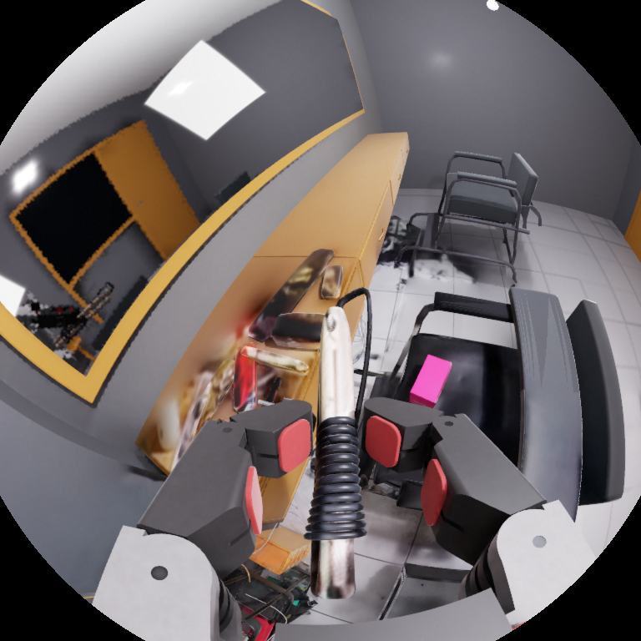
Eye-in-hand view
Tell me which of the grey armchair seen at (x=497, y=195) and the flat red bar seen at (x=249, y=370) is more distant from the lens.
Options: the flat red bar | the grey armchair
the grey armchair
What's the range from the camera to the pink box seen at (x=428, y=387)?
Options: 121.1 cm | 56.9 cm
56.9 cm
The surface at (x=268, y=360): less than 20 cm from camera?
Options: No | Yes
No
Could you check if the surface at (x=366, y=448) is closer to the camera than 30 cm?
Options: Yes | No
Yes
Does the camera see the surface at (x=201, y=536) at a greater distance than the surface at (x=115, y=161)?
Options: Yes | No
No
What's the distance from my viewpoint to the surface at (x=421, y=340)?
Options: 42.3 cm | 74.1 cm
74.1 cm
